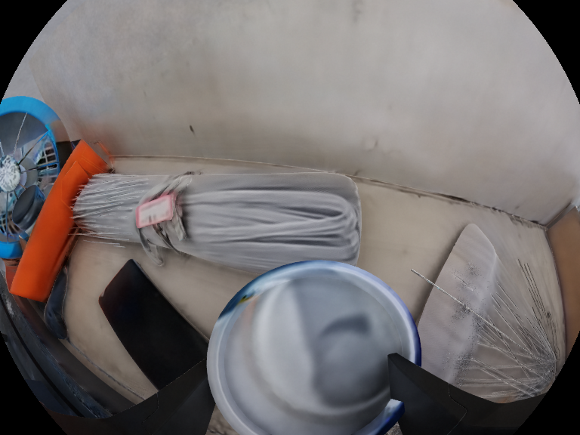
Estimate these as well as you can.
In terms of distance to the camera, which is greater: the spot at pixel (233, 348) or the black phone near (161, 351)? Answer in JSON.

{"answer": "black phone near (161, 351)"}

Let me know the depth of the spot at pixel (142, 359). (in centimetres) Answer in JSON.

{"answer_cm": 13.4}

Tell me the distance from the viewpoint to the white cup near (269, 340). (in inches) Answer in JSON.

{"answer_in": 3.1}

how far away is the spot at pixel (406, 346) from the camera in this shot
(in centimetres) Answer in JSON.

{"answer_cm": 7.0}

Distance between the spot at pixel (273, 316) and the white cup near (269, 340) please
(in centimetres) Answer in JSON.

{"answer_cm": 1.0}

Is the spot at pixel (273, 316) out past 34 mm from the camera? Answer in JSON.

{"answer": true}

